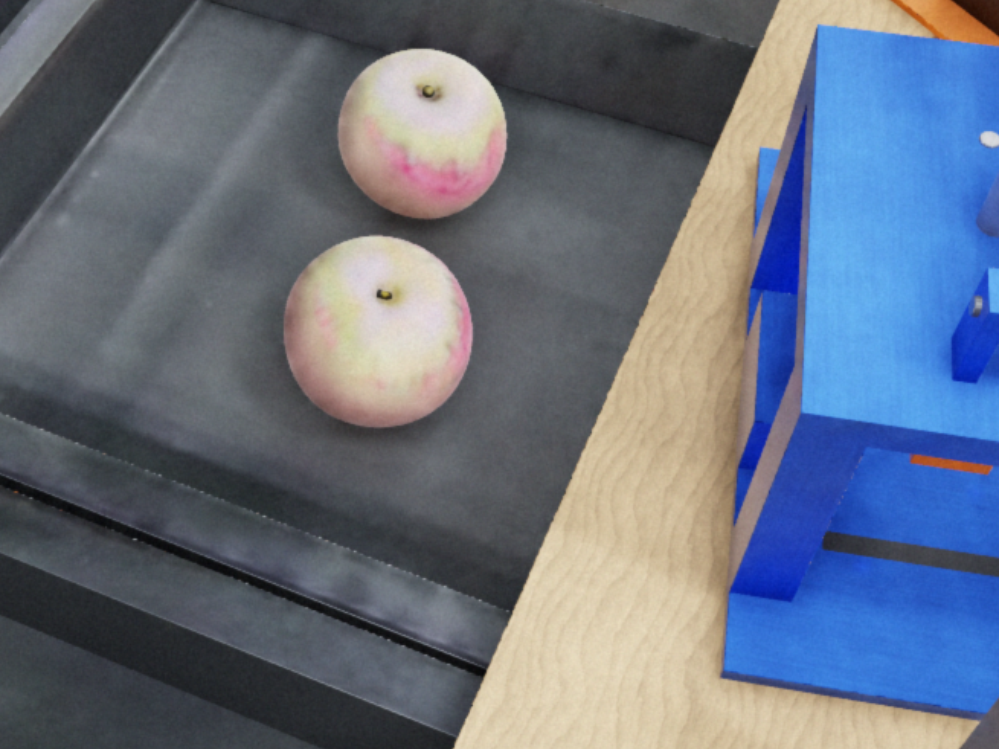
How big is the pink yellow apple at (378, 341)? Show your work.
Real span ≈ 8.2 cm
Edges: (378, 236), (378, 426)
Apparent span = 426 − 236 = 190 px
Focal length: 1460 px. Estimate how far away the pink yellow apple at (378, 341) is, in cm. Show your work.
Distance = focal length × real span ÷ apparent span = 1460 × 8.2 ÷ 190 = 63.0 cm
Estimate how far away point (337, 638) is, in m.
0.537
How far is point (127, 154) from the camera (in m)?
0.764
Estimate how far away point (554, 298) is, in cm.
71.2
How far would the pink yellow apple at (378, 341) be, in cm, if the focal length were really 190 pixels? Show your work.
Distance = focal length × real span ÷ apparent span = 190 × 8.2 ÷ 190 = 8.2 cm
